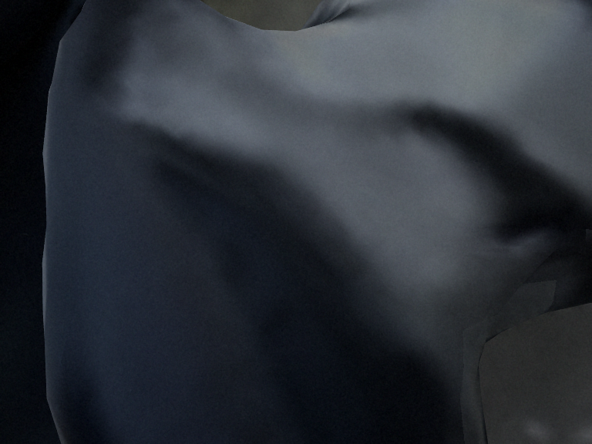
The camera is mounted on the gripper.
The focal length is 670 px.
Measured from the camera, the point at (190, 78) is 3.6 in away.
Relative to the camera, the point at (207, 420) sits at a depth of 3.1 in.
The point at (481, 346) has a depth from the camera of 4.2 in.
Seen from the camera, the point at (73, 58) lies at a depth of 3.6 in.
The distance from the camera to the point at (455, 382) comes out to 3.9 in.
